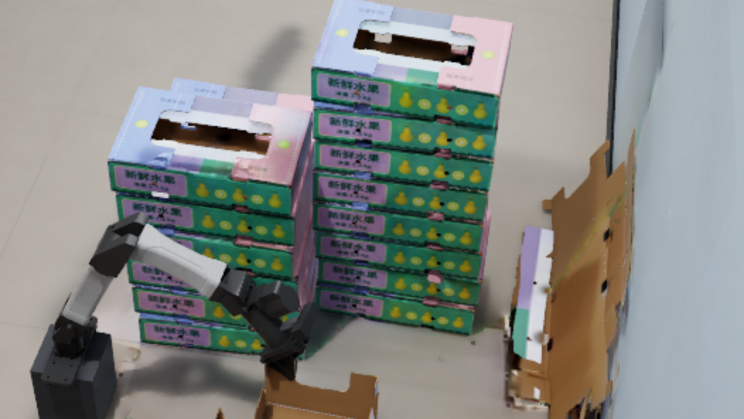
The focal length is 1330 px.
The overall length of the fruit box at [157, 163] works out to 0.41 m.
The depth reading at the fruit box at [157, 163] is 2.82 m.
